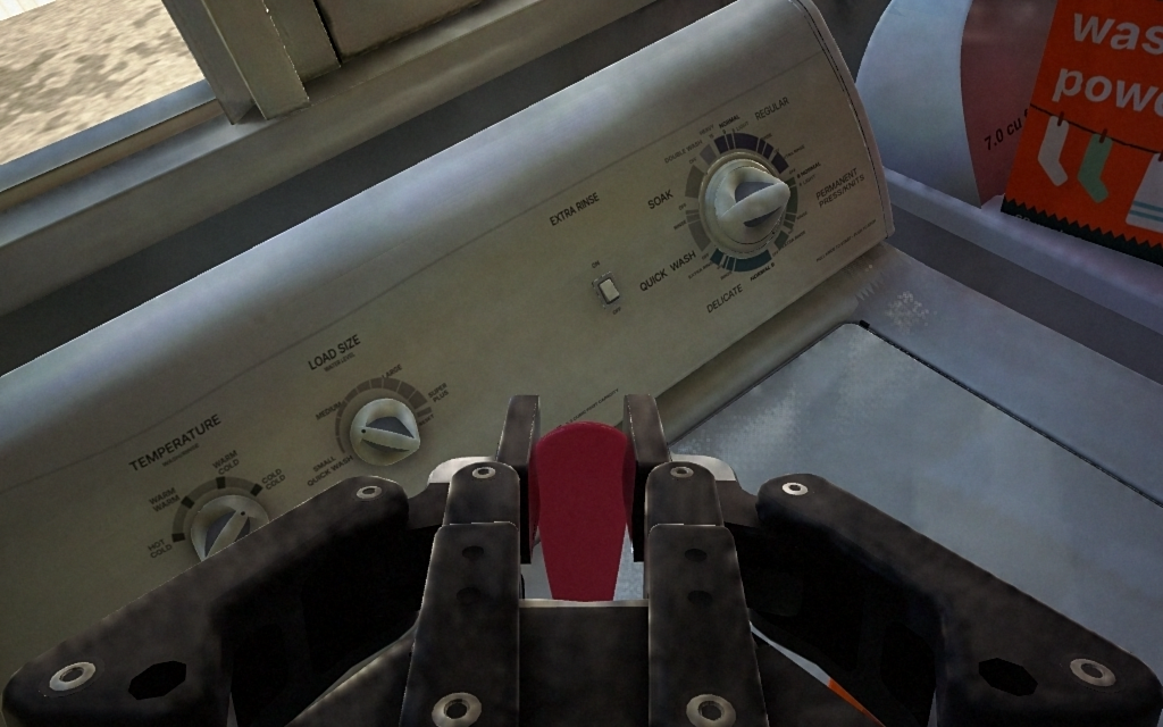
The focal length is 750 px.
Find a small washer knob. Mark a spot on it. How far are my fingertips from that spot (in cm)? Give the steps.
Where the fingertips would meet: pixel (583, 435), depth ≈ 17.7 cm
Small washer knob: pixel (383, 418), depth ≈ 43.0 cm
Ahead = object depth - fingertip depth = 43.0 - 17.7 = 25.3 cm
Right of the fingertips ≈ -11.4 cm
Down from the fingertips ≈ 1.5 cm
Total distance = √(ahead² + right² + down²) = √(25.3² + (-11.4)² + 1.5²) = 27.8 cm
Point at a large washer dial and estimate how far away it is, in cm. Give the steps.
Pixel: (717, 201)
Edges: (723, 245), (762, 165)
Size in pixels = √((762 - 723)² + (245 - 165)²) = 89 px
Real size ≈ 6.2 cm
Distance = focal length × real size / size in pixels = 750 × 6.2 / 89 = 52.2 cm
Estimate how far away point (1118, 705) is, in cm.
8.1
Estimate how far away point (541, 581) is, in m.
0.467
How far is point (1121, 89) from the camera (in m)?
0.502
